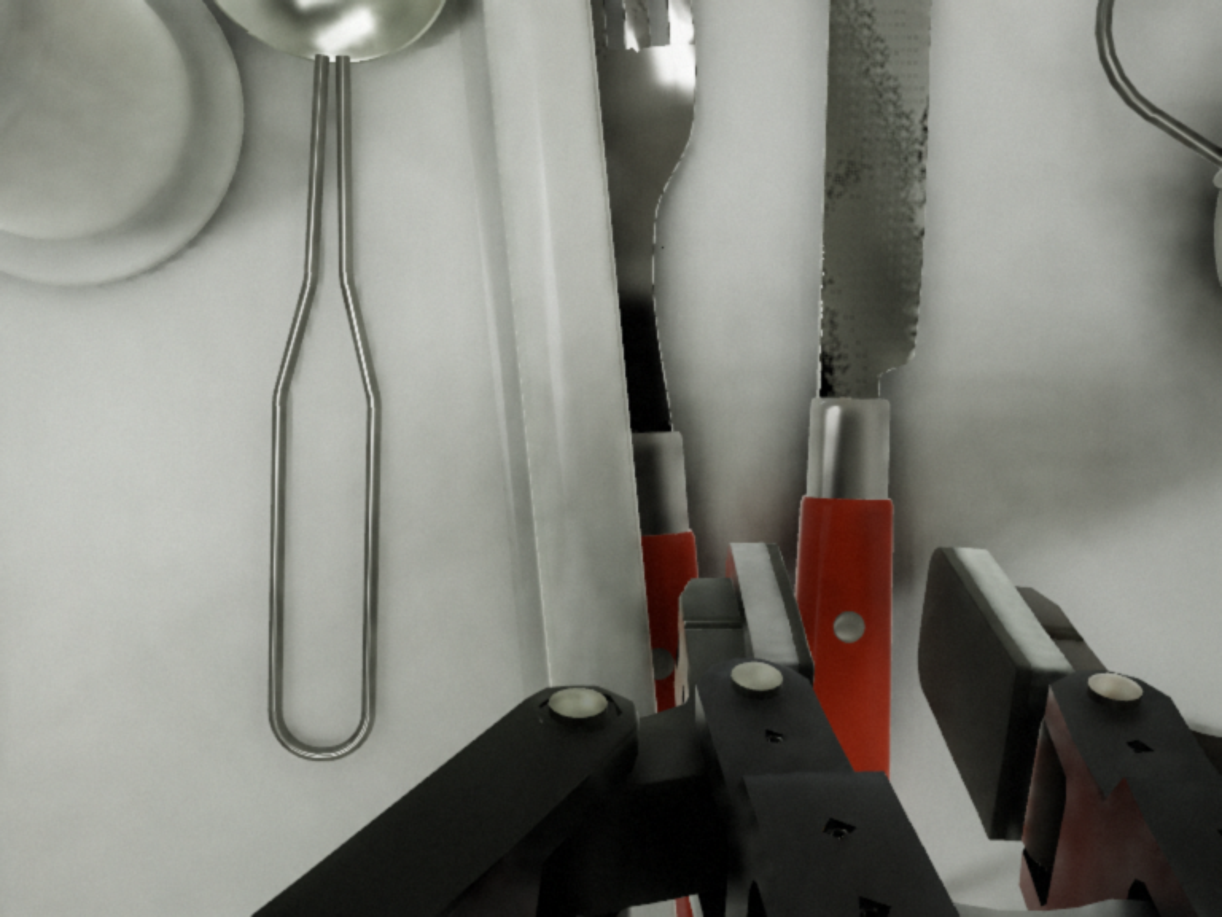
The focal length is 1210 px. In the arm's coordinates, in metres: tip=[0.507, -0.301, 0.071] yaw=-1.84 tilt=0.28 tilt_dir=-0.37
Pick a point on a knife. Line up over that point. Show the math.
Knife: at (861, 515)
Where the gripper would land: (824, 595)
Error right in the picture ≈ 0.005 m
Error up in the picture ≈ 0.013 m
Picture right, in the arm's axes = (cos(yaw), sin(yaw)) = (cos(-1.84), sin(-1.84)) = (-0.266, -0.964)
Picture up, in the arm's axes = (-sin(yaw), cos(yaw)) = (0.964, -0.266)
Move = error right × picture right + error up × picture up = 0.005 × (-0.266, -0.964) + 0.013 × (0.964, -0.266) = (0.011, -0.008) m
Goal = tip + move = (0.507, -0.301) + (0.011, -0.008) = (0.518, -0.309) m
Distance to move = √(0.011² + (-0.008)²) = 0.014 m
Lined up before the move (within 0.02 m)? 0.014 < 0.02, so yes
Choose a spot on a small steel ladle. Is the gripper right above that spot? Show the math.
Small steel ladle: at (347, 43)
Where the gripper would land: (824, 595)
Error right in the picture ≈ -0.074 m
Error up in the picture ≈ 0.080 m
Picture right, in the arm's axes = (cos(yaw), sin(yaw)) = (cos(-1.84), sin(-1.84)) = (-0.266, -0.964)
Picture up, in the arm's axes = (-sin(yaw), cos(yaw)) = (0.964, -0.266)
Move = error right × picture right + error up × picture up = -0.074 × (-0.266, -0.964) + 0.080 × (0.964, -0.266) = (0.097, 0.050) m
Goal = tip + move = (0.507, -0.301) + (0.097, 0.050) = (0.604, -0.251) m
Distance to move = √(0.097² + 0.050²) = 0.109 m
Lined up (within 0.02 m)? 0.109 ≥ 0.02, so no
